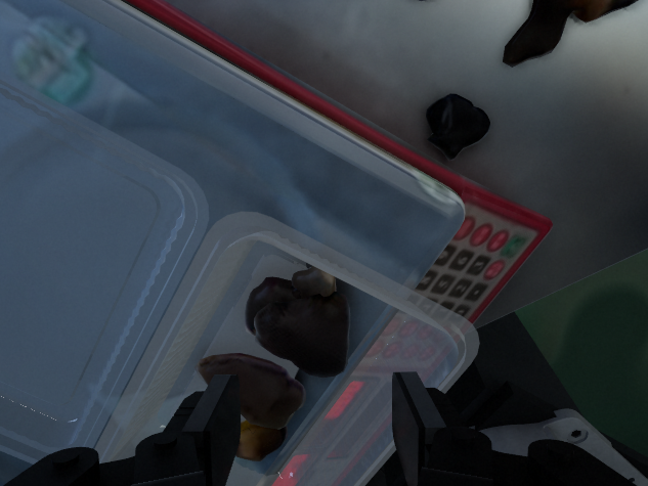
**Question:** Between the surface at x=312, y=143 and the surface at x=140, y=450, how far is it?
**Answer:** 135 millimeters

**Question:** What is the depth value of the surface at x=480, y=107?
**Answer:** 308 millimeters

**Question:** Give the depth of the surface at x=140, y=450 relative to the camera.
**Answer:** 103 millimeters

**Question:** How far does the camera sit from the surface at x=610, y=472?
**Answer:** 93 millimeters

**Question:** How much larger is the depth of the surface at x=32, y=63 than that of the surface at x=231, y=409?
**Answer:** 50 millimeters

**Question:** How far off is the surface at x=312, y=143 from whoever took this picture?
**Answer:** 203 millimeters

